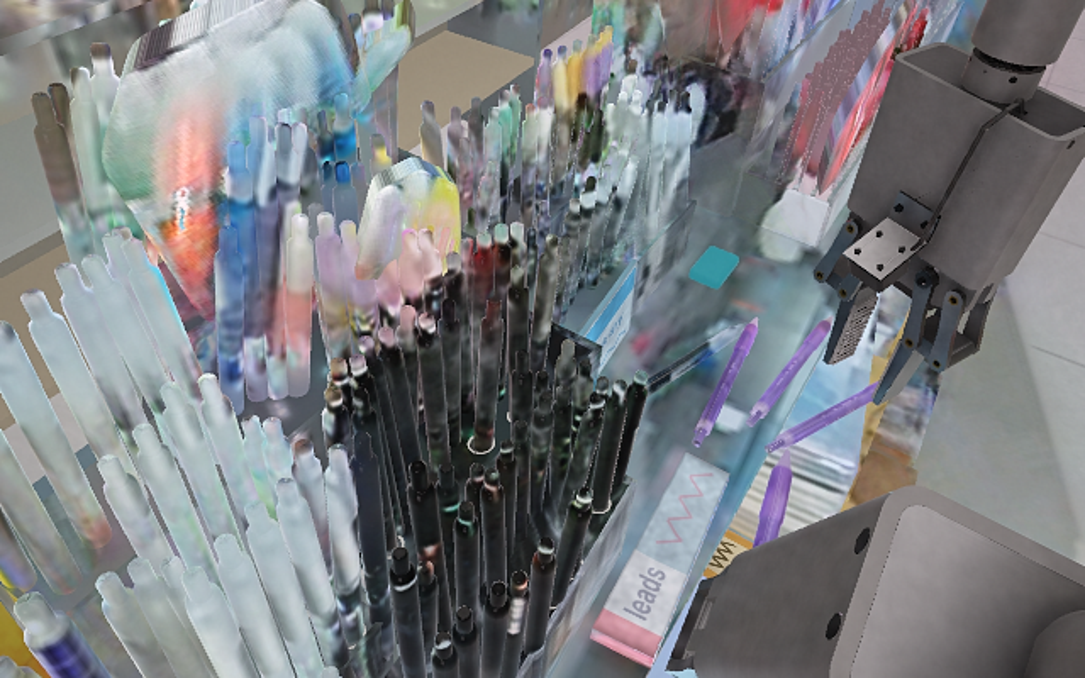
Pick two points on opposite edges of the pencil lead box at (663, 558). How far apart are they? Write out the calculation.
Real size ≈ 3.5 cm
Edges: (635, 544), (691, 572)
Size in the image = √((691 - 635)² + (572 - 544)²) = 63 px
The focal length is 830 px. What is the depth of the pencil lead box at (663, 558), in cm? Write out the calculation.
Depth = focal length · real size / size in the image = 830 · 3.5 / 63 = 46.1 cm
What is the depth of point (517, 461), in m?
0.374
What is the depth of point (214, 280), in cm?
32.4
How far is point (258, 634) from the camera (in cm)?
27.0
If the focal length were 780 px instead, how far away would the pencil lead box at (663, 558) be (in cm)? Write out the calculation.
Depth = focal length · real size / size in the image = 780 · 3.5 / 63 = 43.3 cm
